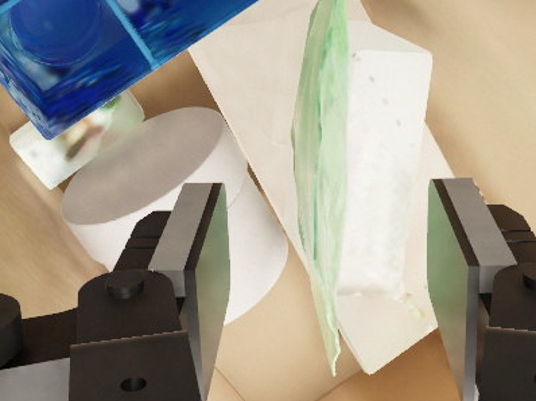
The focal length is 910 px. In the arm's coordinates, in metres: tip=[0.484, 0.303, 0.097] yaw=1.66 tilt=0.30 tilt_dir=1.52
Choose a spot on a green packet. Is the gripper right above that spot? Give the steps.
Green packet: at (315, 136)
Going straight down, the gripper lands at: (317, 231)
Error right in the picture ≈ 0.008 m
Error up in the picture ≈ 0.008 m
Picture right, in the arm's axes = (cos(yaw), sin(yaw)) = (cos(1.66), sin(1.66)) = (-0.089, 0.996)
Picture up, in the arm's axes = (-sin(yaw), cos(yaw)) = (-0.996, -0.089)
Move = error right × picture right + error up × picture up = 0.008 × (-0.089, 0.996) + 0.008 × (-0.996, -0.089) = (-0.009, 0.007) m
Target = tip + move = (0.484, 0.303) + (-0.009, 0.007) = (0.475, 0.310) m
Distance to move = √((-0.009)² + 0.007²) = 0.011 m
Lined up (within 0.02 m)? 0.011 < 0.02, so yes
